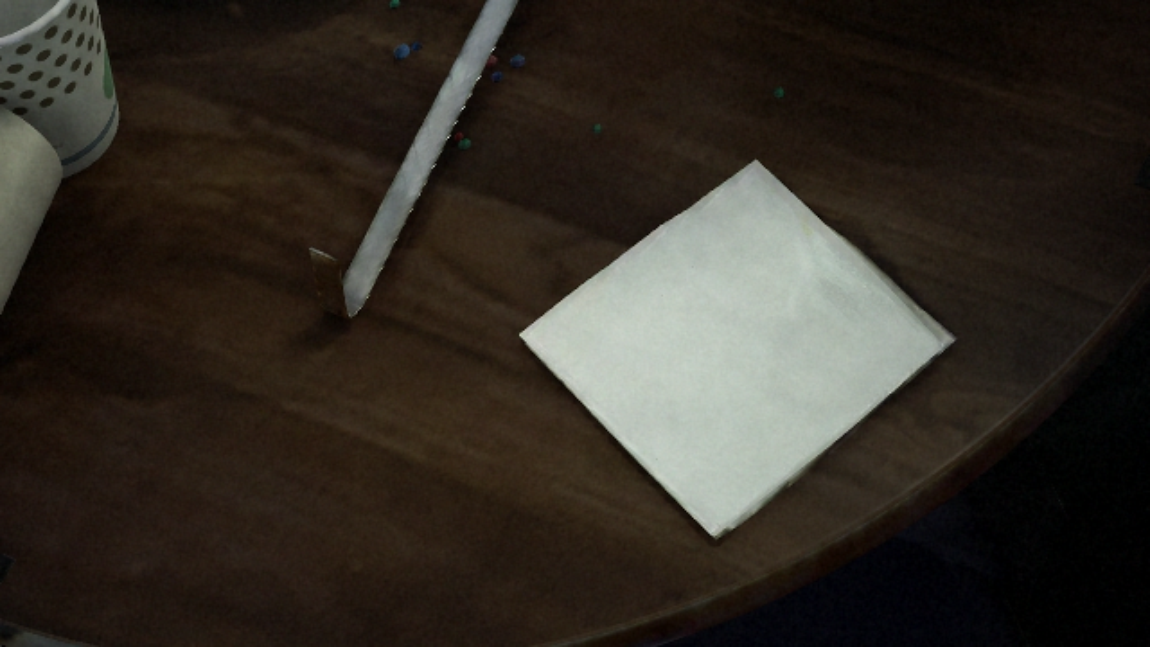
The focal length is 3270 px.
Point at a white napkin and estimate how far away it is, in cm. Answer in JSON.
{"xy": [653, 344], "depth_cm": 128.8}
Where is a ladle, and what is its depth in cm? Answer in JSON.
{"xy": [460, 88], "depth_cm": 133.0}
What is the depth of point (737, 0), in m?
1.37
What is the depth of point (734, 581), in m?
1.23
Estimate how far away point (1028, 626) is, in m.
2.35
